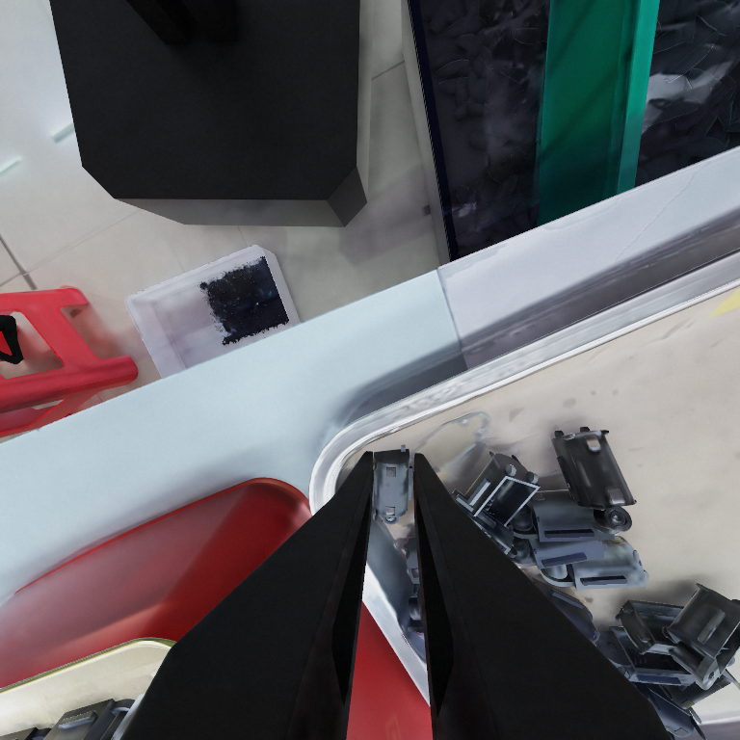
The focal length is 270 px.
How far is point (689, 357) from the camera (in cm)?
10.1
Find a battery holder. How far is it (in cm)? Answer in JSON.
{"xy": [397, 469], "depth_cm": 10.7}
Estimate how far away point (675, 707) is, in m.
0.125
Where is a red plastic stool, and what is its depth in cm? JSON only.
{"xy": [45, 388], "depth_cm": 75.0}
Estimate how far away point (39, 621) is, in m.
0.115
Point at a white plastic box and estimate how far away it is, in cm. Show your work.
Location: (180, 344)
Opposite edges: (141, 338), (285, 280)
Span in the image = sqrt((285 - 141)^2 + (338 - 280)^2) = 155 px
Actual span: about 50.6 cm
Distance = focal length * actual span / span in the image = 270 * 50.6 / 155 = 88.1 cm
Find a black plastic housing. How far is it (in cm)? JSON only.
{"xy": [586, 473], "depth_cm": 9.6}
